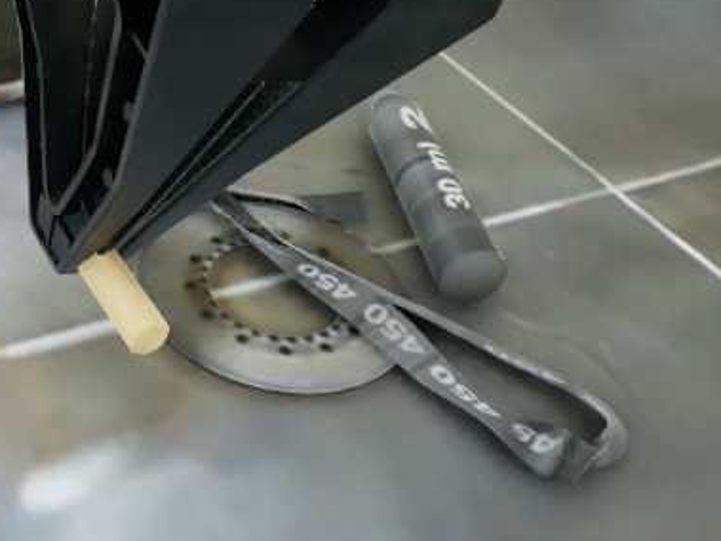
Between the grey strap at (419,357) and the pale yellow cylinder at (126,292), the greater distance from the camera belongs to the grey strap.
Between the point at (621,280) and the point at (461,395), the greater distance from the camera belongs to the point at (621,280).
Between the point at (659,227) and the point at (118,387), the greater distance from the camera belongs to the point at (659,227).
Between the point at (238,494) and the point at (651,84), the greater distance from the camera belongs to the point at (651,84).
